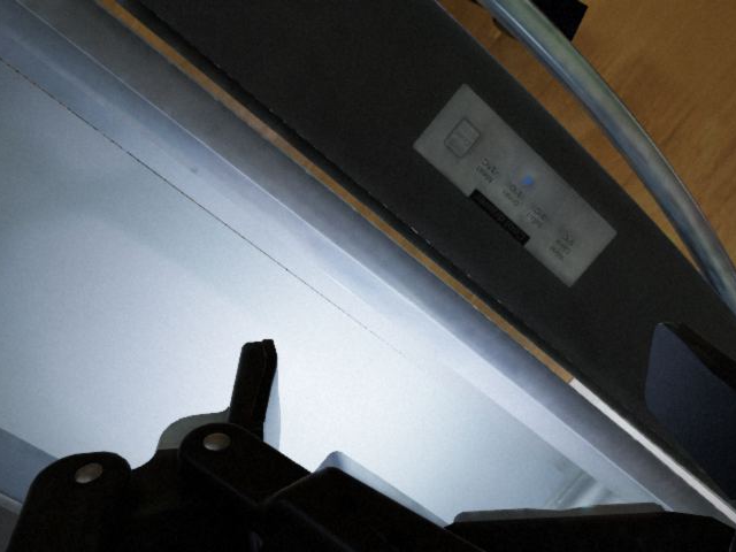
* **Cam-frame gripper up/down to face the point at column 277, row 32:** up
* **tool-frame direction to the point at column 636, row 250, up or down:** down
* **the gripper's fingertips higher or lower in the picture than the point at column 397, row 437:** higher
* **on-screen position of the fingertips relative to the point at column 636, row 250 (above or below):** below
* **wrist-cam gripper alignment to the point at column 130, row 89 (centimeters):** 13.8 to the left, 4.2 up
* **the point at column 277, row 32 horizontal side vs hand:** left
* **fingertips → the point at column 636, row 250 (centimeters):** 32.9
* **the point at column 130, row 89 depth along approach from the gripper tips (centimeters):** 27.6
